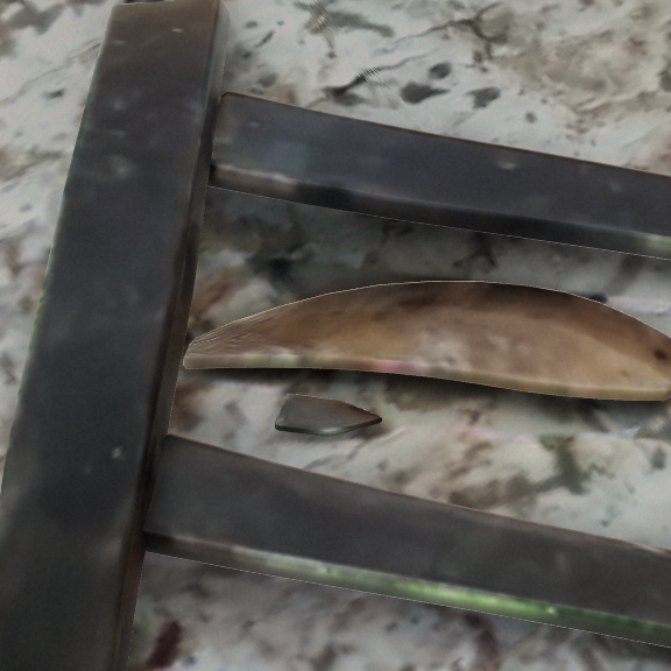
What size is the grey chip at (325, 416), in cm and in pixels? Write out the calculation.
Physical span ≈ 4.0 cm
Endpoints: (278, 411), (378, 423)
Span in pixels = √((378 - 278)² + (423 - 411)²) = 101 px
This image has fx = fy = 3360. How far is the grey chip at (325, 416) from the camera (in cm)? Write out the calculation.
Depth = focal length × physical span / span in pixels = 3360 × 4.0 / 101 = 133.1 cm
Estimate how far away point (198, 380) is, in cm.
134.2
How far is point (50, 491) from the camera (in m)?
1.243
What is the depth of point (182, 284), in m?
1.292
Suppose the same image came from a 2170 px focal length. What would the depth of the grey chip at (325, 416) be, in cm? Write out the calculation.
Depth = focal length × physical span / span in pixels = 2170 × 4.0 / 101 = 85.9 cm
